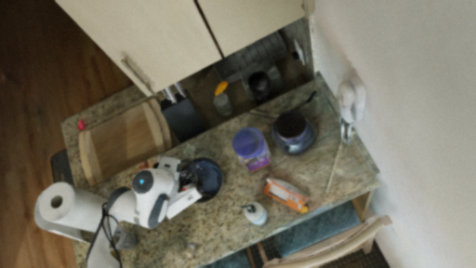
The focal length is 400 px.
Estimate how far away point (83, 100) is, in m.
3.123
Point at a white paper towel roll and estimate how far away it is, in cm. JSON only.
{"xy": [67, 210], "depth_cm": 136.8}
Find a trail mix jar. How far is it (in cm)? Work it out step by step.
Pixel: (263, 157)
Edges: (240, 163), (269, 149)
Apparent size = sqrt((269 - 240)**2 + (163 - 149)**2) = 32 px
Real size ~ 11.7 cm
Depth = focal length * real size / apparent size = 400 * 11.7 / 32 = 146.2 cm
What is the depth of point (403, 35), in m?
0.724
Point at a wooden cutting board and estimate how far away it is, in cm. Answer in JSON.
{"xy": [82, 135], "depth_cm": 193.1}
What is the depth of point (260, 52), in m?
1.881
